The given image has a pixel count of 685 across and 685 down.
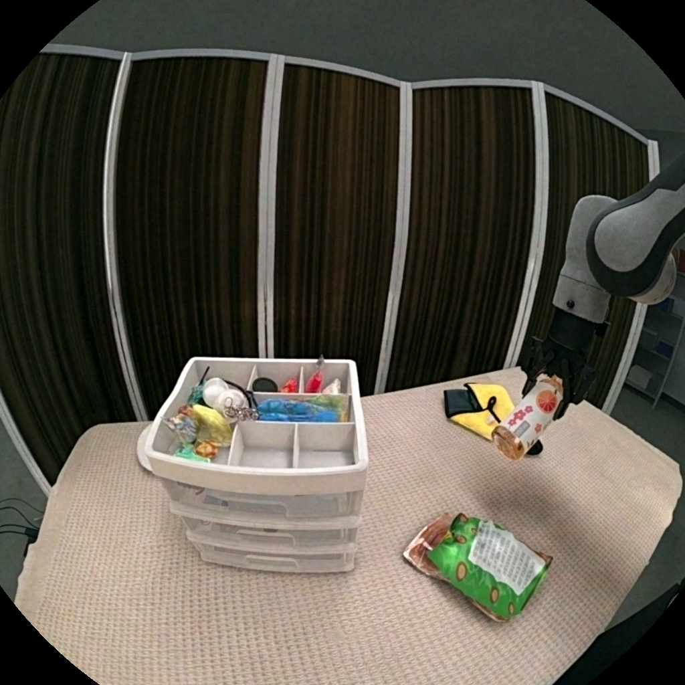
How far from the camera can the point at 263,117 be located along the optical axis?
66.8cm

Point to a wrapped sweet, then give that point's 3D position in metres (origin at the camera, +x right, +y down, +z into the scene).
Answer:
(188, 427), at (-0.157, 0.087, 0.259)

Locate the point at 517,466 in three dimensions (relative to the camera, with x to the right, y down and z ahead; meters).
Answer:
(0.351, 0.249, 0.471)

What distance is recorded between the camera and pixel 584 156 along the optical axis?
1.922ft

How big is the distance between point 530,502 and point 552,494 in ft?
0.20

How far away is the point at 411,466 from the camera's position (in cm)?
49.4

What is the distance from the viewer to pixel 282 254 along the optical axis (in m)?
0.87

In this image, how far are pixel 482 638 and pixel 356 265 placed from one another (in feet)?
3.38

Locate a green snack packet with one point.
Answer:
(473, 554)

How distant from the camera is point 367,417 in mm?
637

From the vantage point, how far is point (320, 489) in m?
0.23

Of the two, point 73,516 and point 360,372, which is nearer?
point 73,516

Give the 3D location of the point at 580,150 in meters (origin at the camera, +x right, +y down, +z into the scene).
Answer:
(0.800, -0.645, 0.582)

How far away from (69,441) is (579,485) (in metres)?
1.28

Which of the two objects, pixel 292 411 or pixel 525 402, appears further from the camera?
pixel 525 402

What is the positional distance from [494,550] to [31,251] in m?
1.08

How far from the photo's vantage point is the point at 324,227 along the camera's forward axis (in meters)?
0.89

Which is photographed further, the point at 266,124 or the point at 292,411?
the point at 266,124

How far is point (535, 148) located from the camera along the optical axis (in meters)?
0.63
